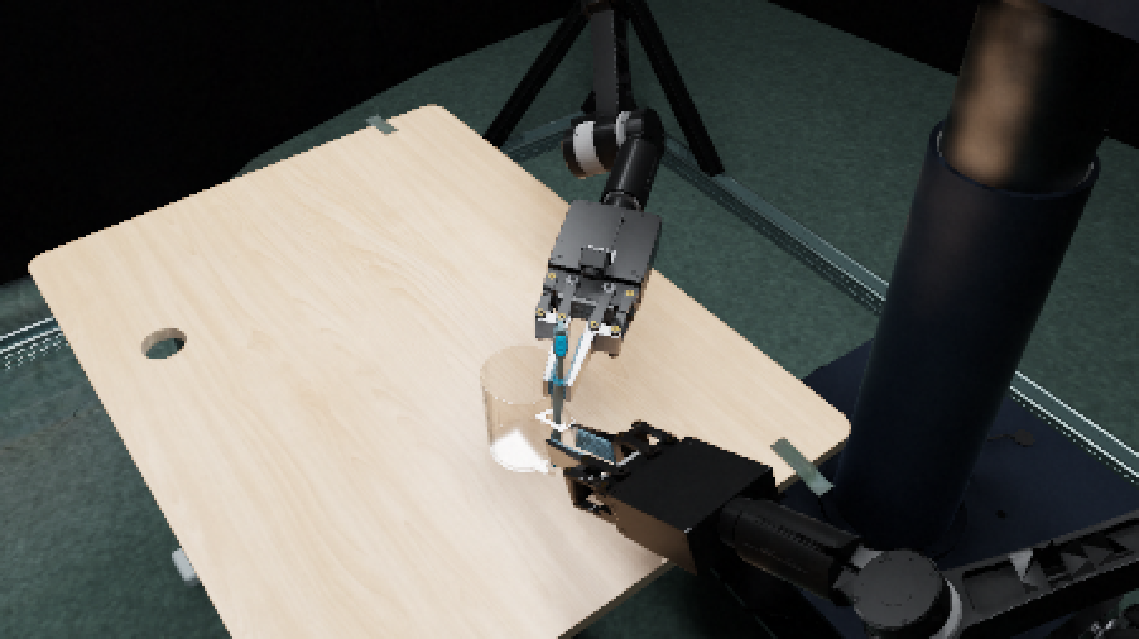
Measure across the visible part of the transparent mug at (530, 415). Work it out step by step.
True size ≈ 11.9 cm
Opposite edges: (521, 346), (538, 469)
Size in pixels = √((538 - 521)² + (469 - 346)²) = 124 px
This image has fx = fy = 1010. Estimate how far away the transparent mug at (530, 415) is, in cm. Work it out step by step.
Distance = focal length · true size / size in pixels = 1010 · 11.9 / 124 = 96.9 cm
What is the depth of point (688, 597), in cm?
157.7
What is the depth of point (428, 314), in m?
1.145
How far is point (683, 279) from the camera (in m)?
2.154
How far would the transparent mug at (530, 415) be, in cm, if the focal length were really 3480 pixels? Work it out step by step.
Distance = focal length · true size / size in pixels = 3480 · 11.9 / 124 = 334.0 cm
